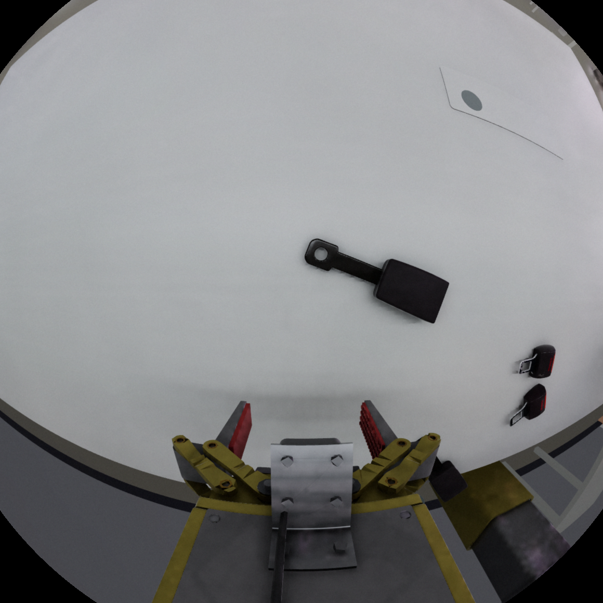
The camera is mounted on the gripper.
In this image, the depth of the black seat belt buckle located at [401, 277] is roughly 25.0 centimeters.
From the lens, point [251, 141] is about 25.7 centimeters away.
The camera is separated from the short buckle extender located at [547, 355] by 26.3 centimeters.
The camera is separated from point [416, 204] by 26.6 centimeters.
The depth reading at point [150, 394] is 29.6 centimeters.
